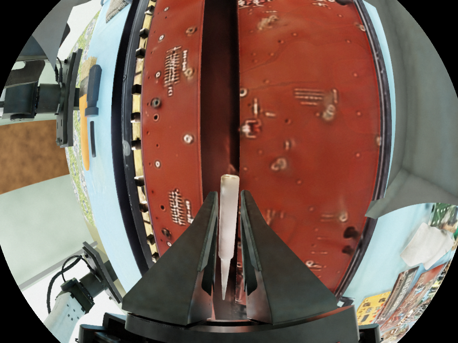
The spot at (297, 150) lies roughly 53 mm from the fingertips.
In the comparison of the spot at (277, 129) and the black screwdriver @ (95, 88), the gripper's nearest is the spot at (277, 129).
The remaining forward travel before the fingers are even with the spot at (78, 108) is 206 mm.
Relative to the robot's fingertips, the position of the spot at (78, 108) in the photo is higher.
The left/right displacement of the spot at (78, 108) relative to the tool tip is 336 mm left.
